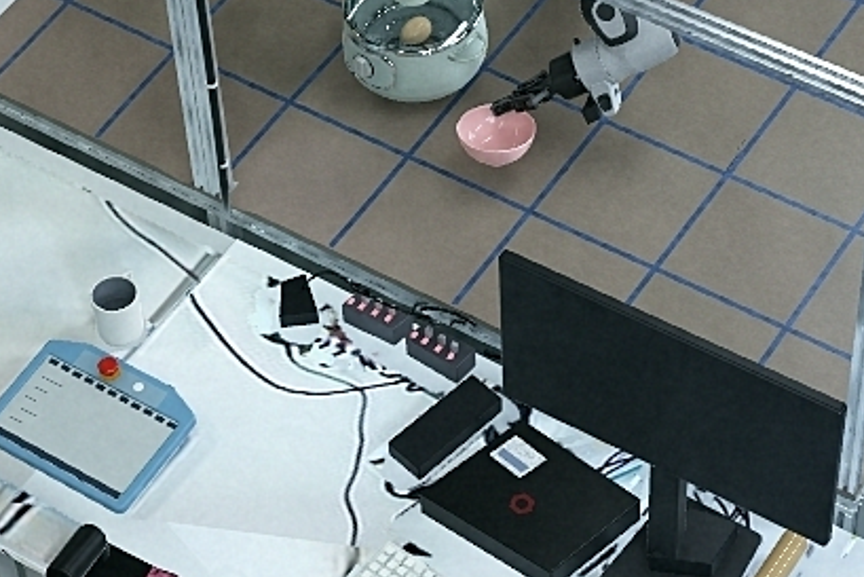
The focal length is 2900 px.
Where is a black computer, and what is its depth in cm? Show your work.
Pixel: (543, 491)
Edge pixels: (463, 460), (599, 551)
Size in pixels = √((599 − 463)² + (551 − 460)²) = 164 px
Real size ≈ 26.0 cm
Distance from the camera = focal length × real size / size in pixels = 2900 × 26.0 / 164 = 459.8 cm
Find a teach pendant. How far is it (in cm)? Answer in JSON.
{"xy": [113, 425], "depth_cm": 462.8}
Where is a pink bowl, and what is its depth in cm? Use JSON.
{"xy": [474, 129], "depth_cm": 488.1}
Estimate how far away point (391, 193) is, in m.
4.863
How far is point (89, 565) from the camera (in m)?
4.411
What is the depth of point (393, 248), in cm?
478.7
